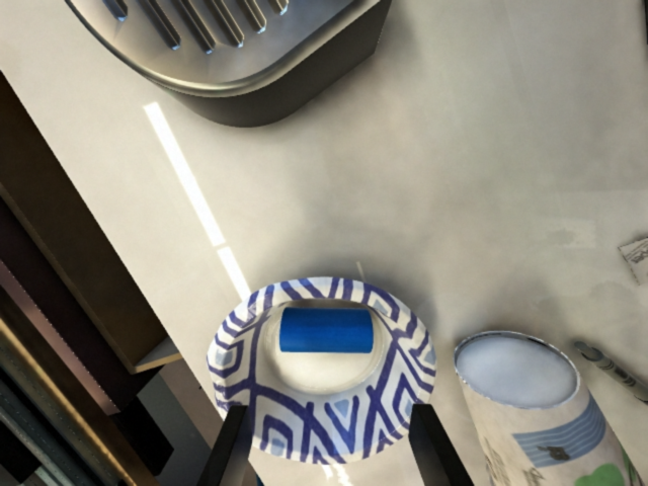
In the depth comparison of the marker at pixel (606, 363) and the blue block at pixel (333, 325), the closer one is the blue block.
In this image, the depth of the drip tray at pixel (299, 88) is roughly 9.9cm.
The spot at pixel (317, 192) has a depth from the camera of 13.1cm.
